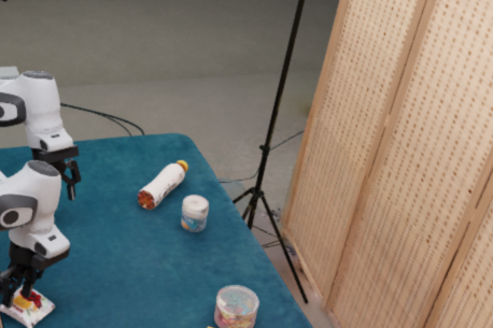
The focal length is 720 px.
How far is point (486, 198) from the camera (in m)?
1.937
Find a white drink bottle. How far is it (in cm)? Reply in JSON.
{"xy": [170, 177], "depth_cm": 210.6}
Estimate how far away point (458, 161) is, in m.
2.053
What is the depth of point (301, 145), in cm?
295.7
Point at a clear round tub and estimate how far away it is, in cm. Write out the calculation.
Pixel: (239, 327)
Edges: (214, 316), (253, 324)
Size in pixels = sqrt((253 - 214)**2 + (324 - 316)**2) = 40 px
Real size ~ 9.7 cm
Distance = focal length * real size / size in pixels = 720 * 9.7 / 40 = 174.6 cm
